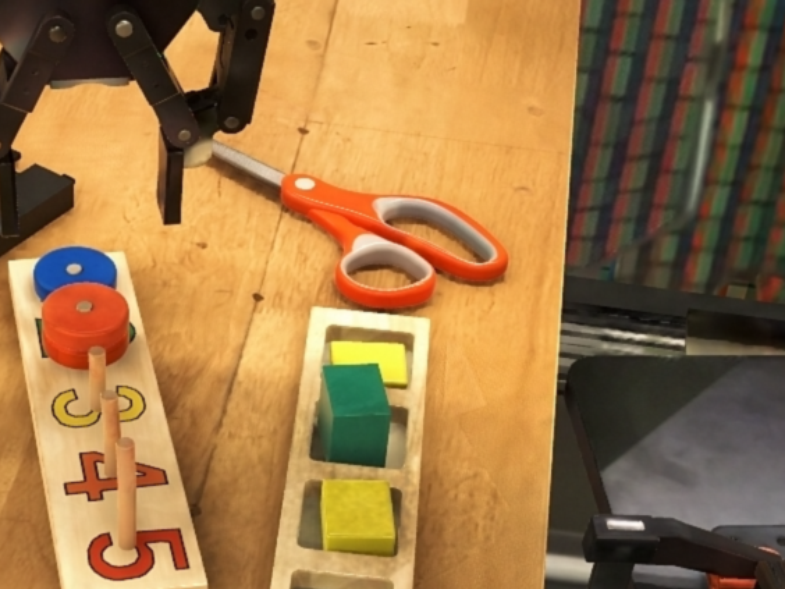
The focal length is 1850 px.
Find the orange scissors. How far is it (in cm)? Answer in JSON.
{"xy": [345, 219], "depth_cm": 88.7}
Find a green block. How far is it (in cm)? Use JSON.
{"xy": [362, 398], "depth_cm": 74.3}
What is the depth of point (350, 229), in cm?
87.7
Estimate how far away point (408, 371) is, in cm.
80.8
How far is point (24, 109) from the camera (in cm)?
69.5
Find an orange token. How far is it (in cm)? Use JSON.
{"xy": [112, 325], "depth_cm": 77.4}
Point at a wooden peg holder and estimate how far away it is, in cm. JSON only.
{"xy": [81, 447], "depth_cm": 74.6}
